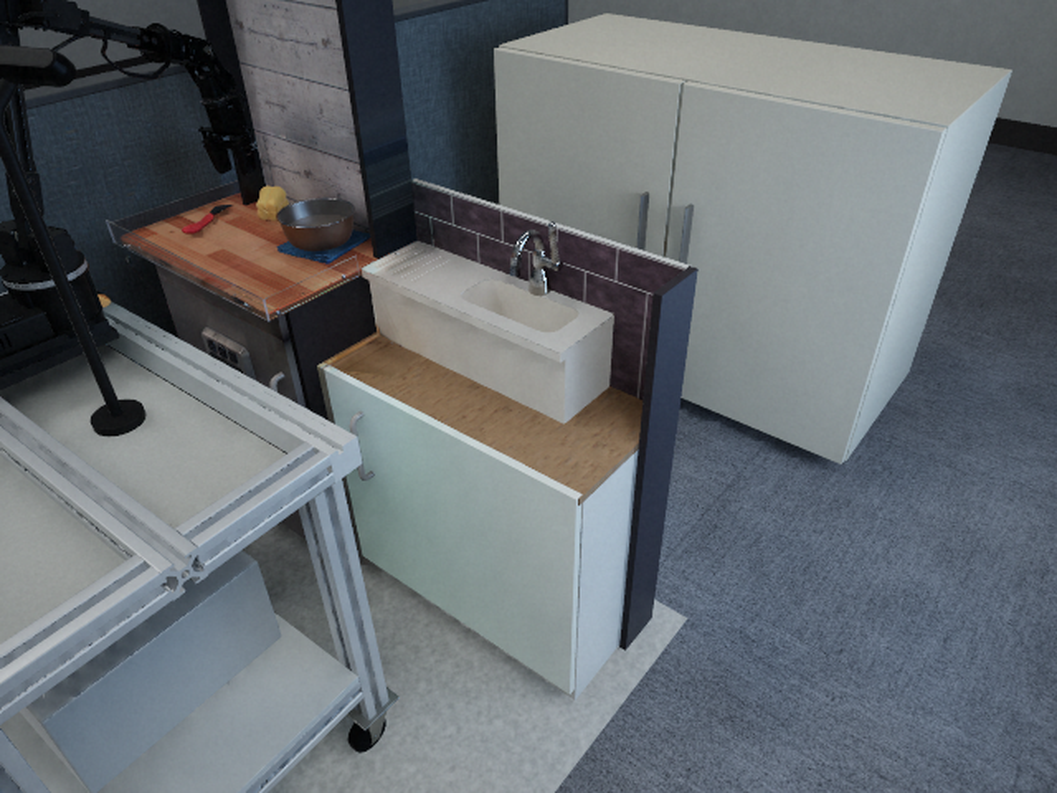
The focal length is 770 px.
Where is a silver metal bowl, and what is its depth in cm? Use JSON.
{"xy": [332, 230], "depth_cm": 116.9}
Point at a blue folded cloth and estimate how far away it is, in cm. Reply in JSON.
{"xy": [327, 260], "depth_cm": 116.8}
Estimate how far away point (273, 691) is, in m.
1.010
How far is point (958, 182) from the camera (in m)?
1.409
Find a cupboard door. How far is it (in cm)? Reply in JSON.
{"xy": [506, 570], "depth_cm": 111.6}
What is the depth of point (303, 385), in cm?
116.9
